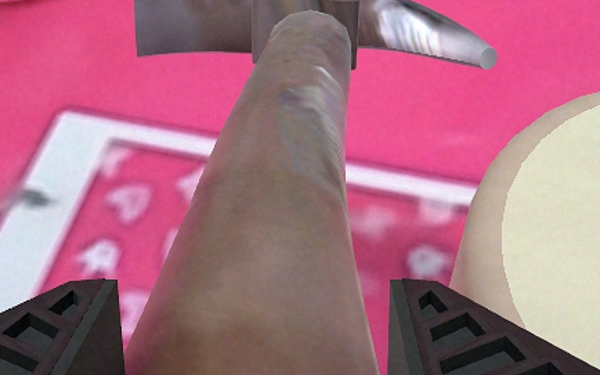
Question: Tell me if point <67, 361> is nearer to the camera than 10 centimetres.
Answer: Yes.

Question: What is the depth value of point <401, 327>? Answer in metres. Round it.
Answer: Roughly 0.07 metres.

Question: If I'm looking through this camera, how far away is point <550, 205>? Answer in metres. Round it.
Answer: Maybe 0.21 metres.

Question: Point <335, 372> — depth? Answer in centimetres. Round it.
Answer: Its depth is about 8 centimetres.

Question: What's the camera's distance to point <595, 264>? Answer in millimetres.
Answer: I'd estimate 201 millimetres.

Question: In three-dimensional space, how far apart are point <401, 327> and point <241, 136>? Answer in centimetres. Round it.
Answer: About 8 centimetres, straight-line.

